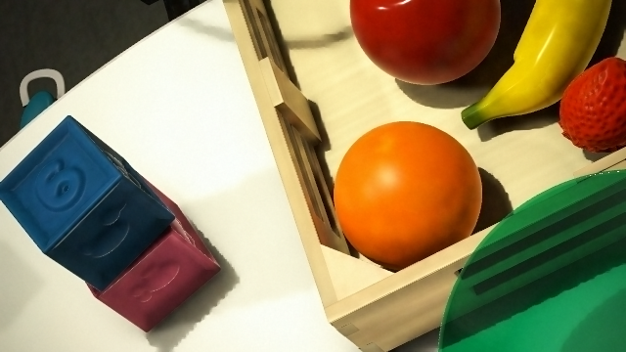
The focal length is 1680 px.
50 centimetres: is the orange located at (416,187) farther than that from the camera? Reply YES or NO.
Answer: YES
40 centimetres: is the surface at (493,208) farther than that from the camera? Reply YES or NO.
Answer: YES
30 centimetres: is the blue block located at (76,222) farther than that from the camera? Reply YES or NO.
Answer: YES
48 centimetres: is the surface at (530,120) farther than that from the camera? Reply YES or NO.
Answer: YES
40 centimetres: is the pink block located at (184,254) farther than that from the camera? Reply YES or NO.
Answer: YES
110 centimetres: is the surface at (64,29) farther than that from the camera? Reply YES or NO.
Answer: YES
